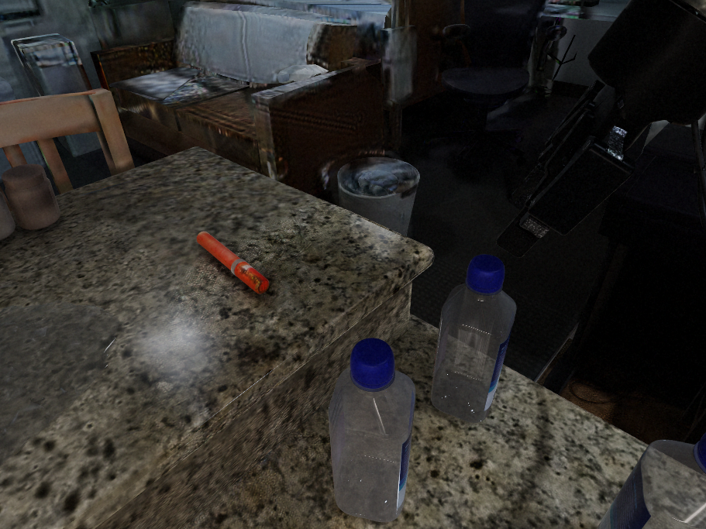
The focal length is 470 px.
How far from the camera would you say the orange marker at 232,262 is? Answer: ~48.7 centimetres
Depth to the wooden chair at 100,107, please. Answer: ~76.0 centimetres
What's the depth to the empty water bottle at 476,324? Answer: ~40.5 centimetres
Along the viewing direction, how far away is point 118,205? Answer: ~62.6 centimetres
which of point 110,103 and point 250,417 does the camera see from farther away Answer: point 110,103
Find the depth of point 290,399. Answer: ~44.9 centimetres
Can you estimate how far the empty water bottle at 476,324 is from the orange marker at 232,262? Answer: ~25.3 centimetres
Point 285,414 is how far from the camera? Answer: ~45.4 centimetres
